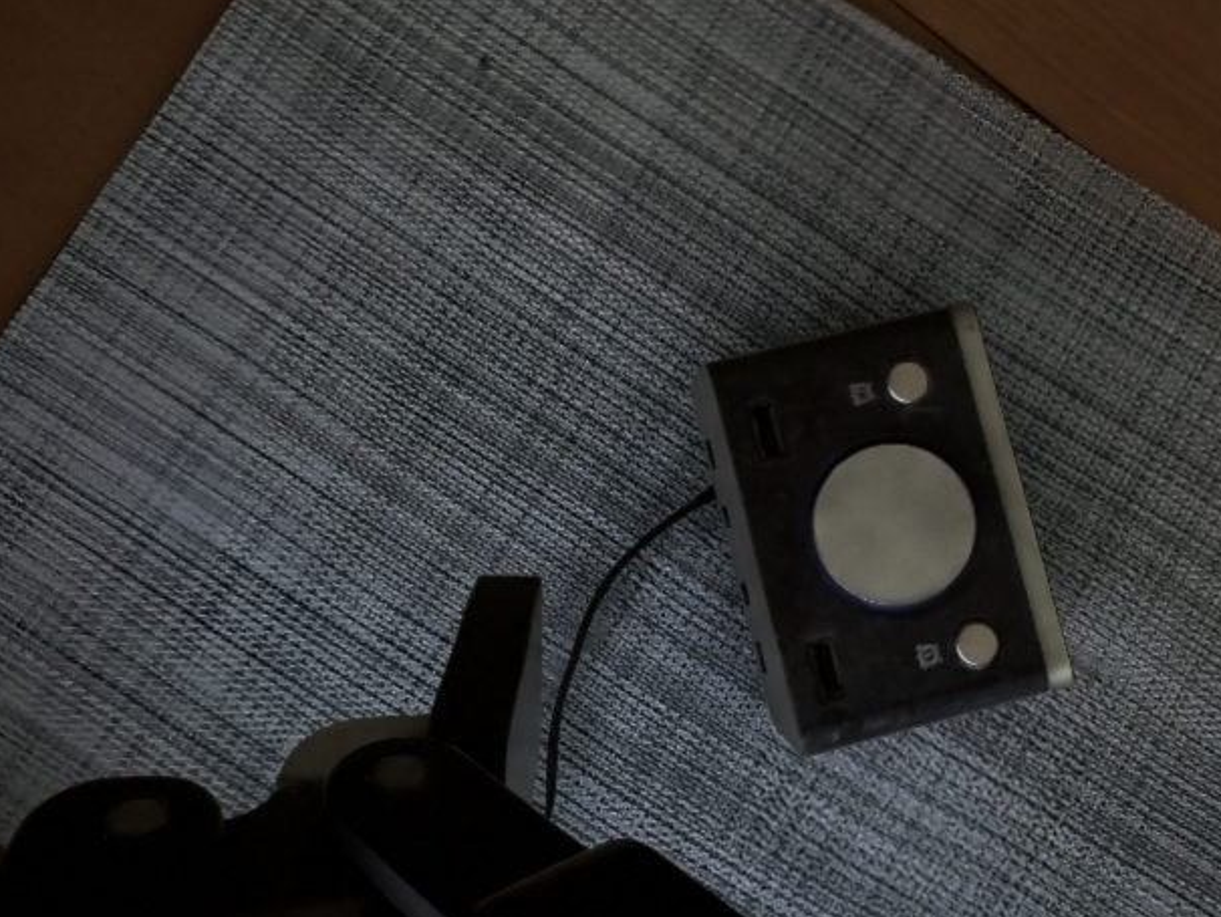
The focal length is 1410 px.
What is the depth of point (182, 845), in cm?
9.9
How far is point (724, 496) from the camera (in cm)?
37.7
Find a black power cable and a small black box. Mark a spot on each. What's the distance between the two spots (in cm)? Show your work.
Black power cable: at (565, 686), depth ≈ 38.7 cm
Small black box: at (855, 637), depth ≈ 33.7 cm
Gap in the image plane ≈ 7.7 cm
Depth gap = 38.7 - 33.7 = 5.0 cm
Distance = √(gap in the image plane² + depth gap²) = √(7.7² + 5.0²) = 9.2 cm
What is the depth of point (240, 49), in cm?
41.1
